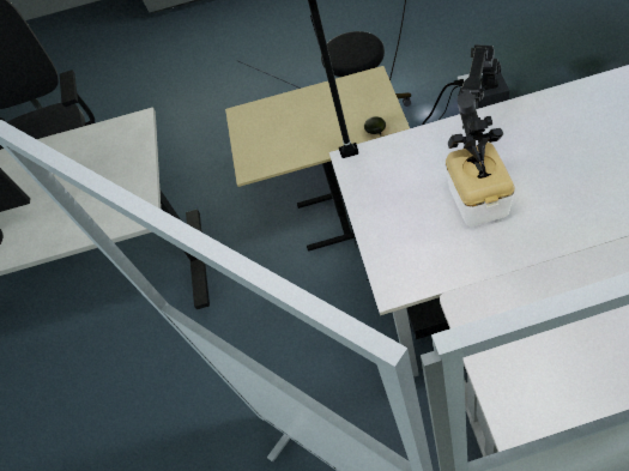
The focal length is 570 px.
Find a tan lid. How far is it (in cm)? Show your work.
Position in the image: (488, 187)
Opposite edges: (455, 185), (503, 161)
Span in the image = √((503 - 455)² + (185 - 161)²) = 54 px
Real span ≈ 18.6 cm
Depth = focal length × real span / span in the image = 570 × 18.6 / 54 = 196.3 cm
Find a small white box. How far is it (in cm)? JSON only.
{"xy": [502, 209], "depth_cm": 203.1}
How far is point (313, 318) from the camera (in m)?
0.78
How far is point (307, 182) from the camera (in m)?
3.33
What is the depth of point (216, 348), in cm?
163.7
